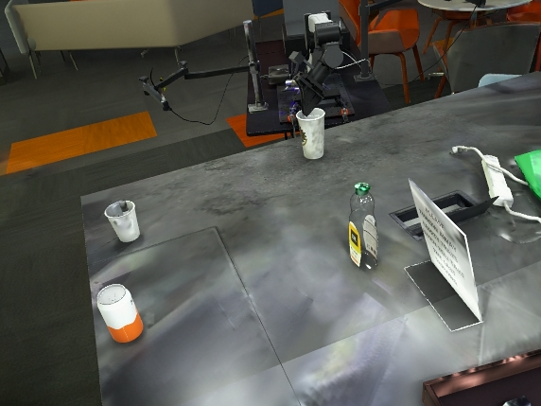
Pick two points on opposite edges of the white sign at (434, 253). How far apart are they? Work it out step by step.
Physical size ~ 29.4 cm
Opposite edges: (422, 191), (451, 332)
Size in the image = sqrt((451 - 422)**2 + (332 - 191)**2) = 144 px
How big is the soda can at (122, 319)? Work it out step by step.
Physical size ~ 13.0 cm
Opposite edges: (107, 285), (132, 340)
Size in the image = sqrt((132 - 107)**2 + (340 - 285)**2) = 60 px
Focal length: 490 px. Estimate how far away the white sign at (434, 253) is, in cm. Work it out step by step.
Depth = focal length * physical size / size in the image = 490 * 29.4 / 144 = 100.0 cm
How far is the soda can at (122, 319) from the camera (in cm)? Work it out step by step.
Depth = focal length * physical size / size in the image = 490 * 13.0 / 60 = 106.2 cm
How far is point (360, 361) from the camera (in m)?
0.962
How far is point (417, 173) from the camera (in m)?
1.484
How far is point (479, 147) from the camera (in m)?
1.570
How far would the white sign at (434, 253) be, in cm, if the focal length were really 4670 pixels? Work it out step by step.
Depth = focal length * physical size / size in the image = 4670 * 29.4 / 144 = 953.5 cm
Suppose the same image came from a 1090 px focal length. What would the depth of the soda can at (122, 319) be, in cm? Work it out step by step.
Depth = focal length * physical size / size in the image = 1090 * 13.0 / 60 = 236.2 cm
